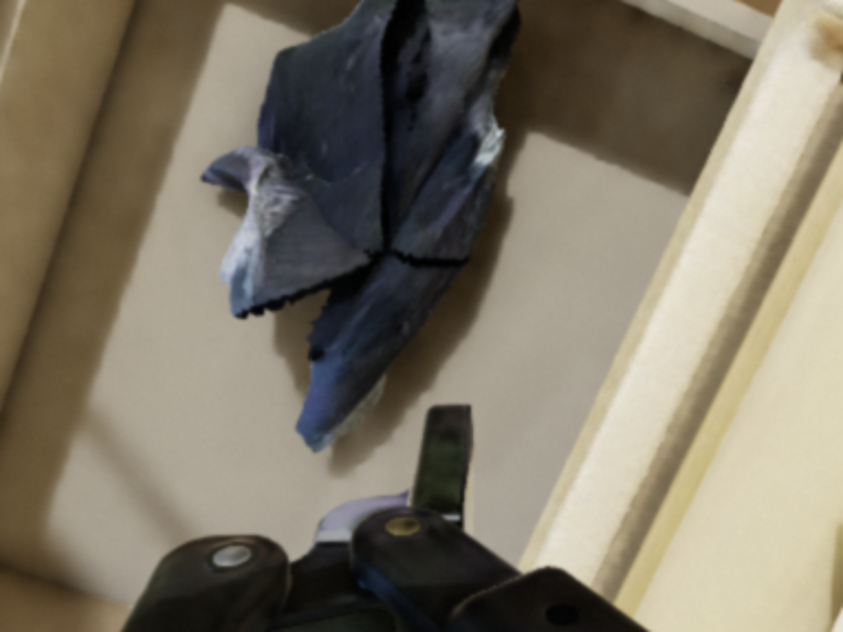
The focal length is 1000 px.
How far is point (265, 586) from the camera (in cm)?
10.5
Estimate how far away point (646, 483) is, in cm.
28.2
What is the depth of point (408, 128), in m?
0.338
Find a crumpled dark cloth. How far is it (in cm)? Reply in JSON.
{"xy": [344, 170], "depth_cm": 34.0}
